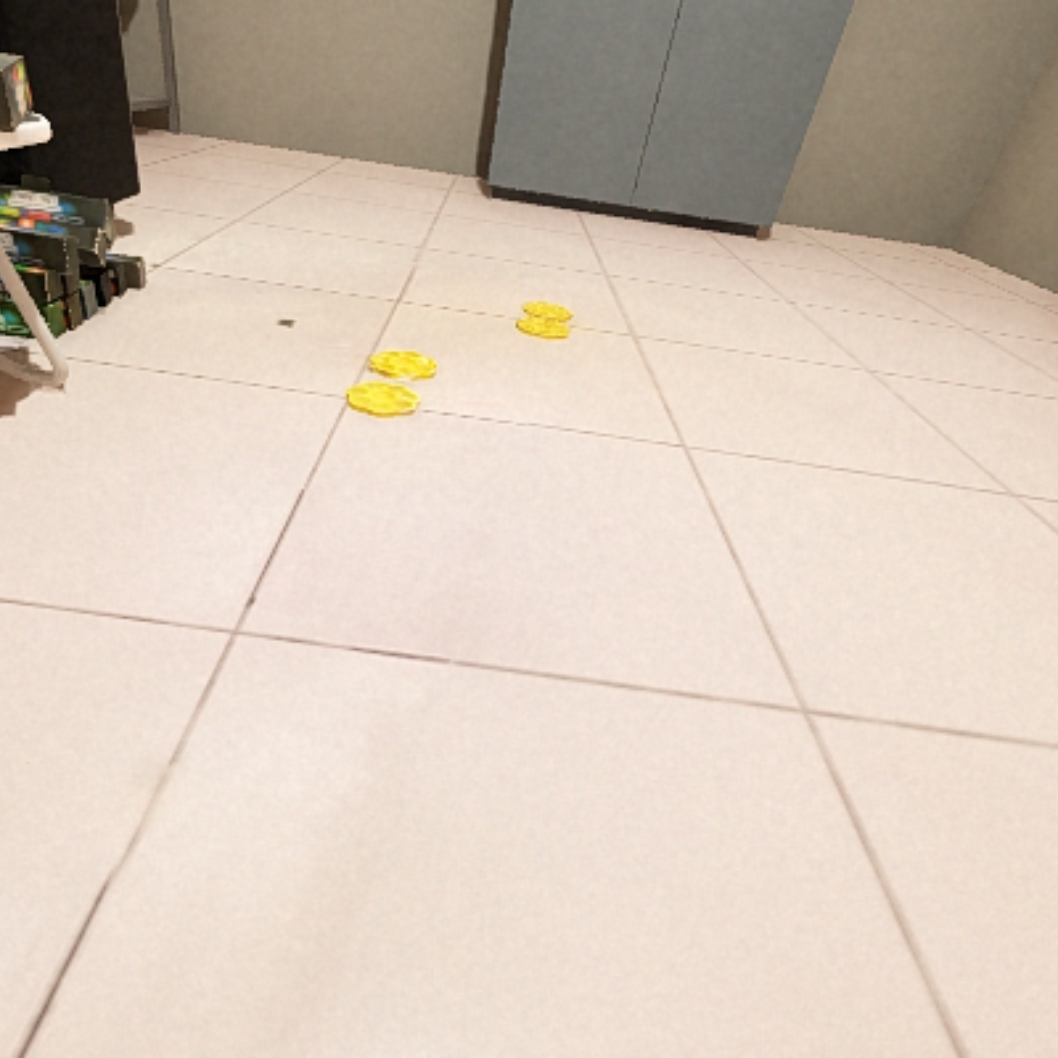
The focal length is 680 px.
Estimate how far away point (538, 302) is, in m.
1.248
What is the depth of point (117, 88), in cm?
116.7
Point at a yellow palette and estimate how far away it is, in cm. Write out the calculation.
Pixel: (390, 398)
Edge pixels: (347, 399), (420, 399)
Apparent size = 420 − 347 = 73 px
Physical size ≈ 9.1 cm
Depth = focal length × physical size ÷ apparent size = 680 × 9.1 ÷ 73 = 84.8 cm
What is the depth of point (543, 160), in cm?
205.7
